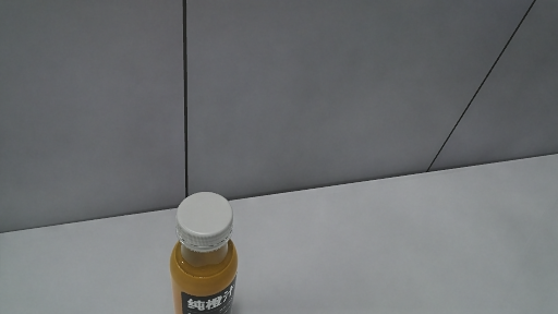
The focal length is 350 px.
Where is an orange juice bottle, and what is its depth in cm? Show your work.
Location: (193, 274)
Edge pixels: (170, 269), (237, 269)
Size in pixels = 237 - 170 = 67 px
True size ~ 5.0 cm
Depth = focal length * true size / size in pixels = 350 * 5.0 / 67 = 26.1 cm
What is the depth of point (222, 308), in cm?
29.2
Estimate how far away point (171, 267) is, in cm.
26.4
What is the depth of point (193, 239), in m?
0.228
